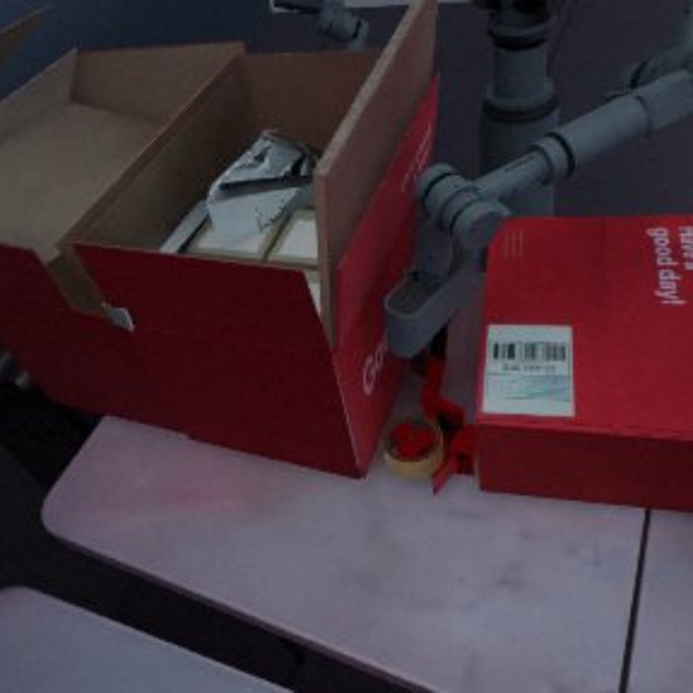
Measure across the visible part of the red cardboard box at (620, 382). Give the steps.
Real size ≈ 43.2 cm
Endpoints: (620, 216), (620, 504)
Size in pixels = 504 − 216 = 288 px
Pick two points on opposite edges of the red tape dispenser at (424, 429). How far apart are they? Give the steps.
Real size ≈ 13.2 cm
Endpoints: (382, 446), (464, 413)
Size in pixels = √((464 − 382)² + (446 − 413)²) = 88 px
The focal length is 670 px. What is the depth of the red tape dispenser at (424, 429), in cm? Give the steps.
Depth = focal length × real size / size in pixels = 670 × 13.2 / 88 = 100.5 cm
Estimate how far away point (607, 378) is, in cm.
83.9
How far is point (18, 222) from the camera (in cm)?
100.4
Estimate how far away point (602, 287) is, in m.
0.94
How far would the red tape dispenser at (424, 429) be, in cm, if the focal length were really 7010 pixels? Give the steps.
Depth = focal length × real size / size in pixels = 7010 × 13.2 / 88 = 1051.5 cm
